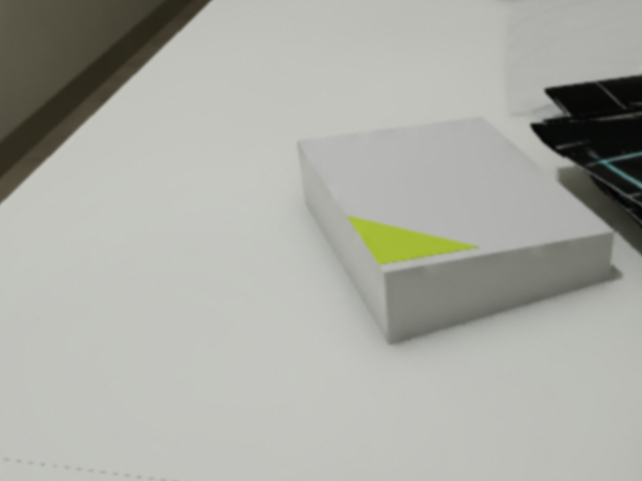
Camera distance of the white box at pixel (424,228) (cm)? Round it. Leave out the unit. 40
Estimate the distance from the camera to the spot at (354,339). (in cm) Round it. Leave out the unit. 40
depth from camera for the spot at (456,282)
(in cm) Round it. Leave out the unit. 39
Is the spot at (612,458) located more distant from the camera compared to the spot at (26,215)? No
